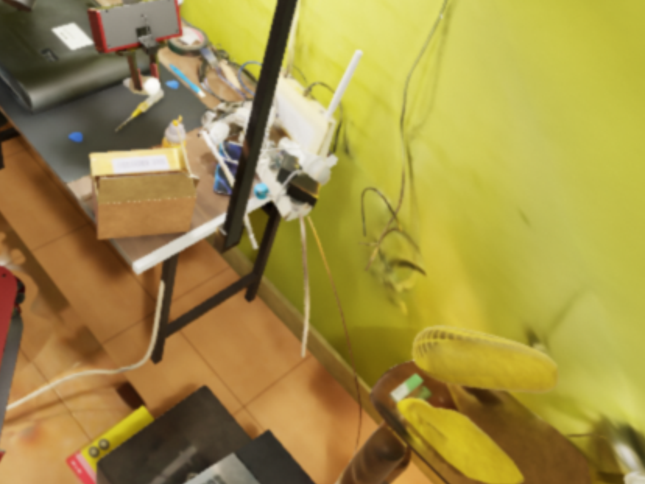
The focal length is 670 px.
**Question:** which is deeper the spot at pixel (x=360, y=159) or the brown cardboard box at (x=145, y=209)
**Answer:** the spot at pixel (x=360, y=159)

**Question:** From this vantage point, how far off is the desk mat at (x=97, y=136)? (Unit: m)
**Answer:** about 1.42 m

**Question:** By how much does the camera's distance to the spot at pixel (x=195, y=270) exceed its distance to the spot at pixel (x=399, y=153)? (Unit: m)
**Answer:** about 0.68 m

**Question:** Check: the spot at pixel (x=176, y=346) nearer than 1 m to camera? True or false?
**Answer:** false

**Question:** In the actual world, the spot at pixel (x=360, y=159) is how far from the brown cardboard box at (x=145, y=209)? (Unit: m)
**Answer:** about 0.55 m

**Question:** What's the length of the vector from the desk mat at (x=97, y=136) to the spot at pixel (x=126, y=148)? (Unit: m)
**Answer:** about 0.07 m

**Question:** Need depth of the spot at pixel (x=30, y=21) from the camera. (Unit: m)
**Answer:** about 1.53 m

